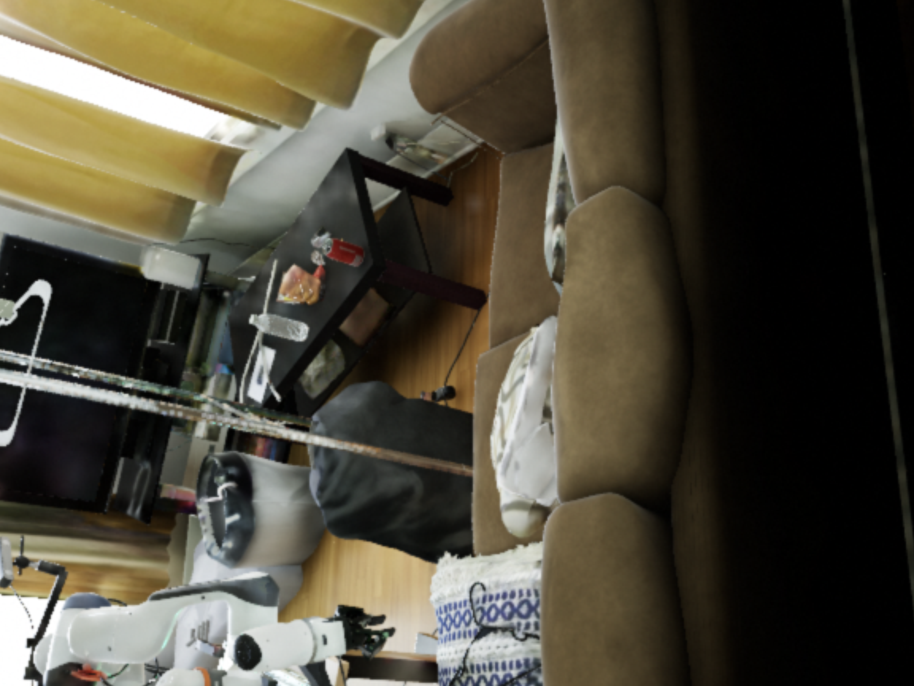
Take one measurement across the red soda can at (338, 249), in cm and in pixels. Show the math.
Physical size ~ 12.8 cm
Opposite edges: (323, 245), (363, 258)
Size in the image = sqrt((363 - 323)**2 + (258 - 245)**2) = 42 px
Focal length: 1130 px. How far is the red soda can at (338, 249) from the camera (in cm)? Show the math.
Distance from the camera = focal length * physical size / size in the image = 1130 * 12.8 / 42 = 344.4 cm
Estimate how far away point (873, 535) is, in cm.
208.9
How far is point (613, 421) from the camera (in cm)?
187.5
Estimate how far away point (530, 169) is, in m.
2.936
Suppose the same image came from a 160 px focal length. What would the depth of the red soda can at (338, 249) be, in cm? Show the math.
Distance from the camera = focal length * physical size / size in the image = 160 * 12.8 / 42 = 48.8 cm
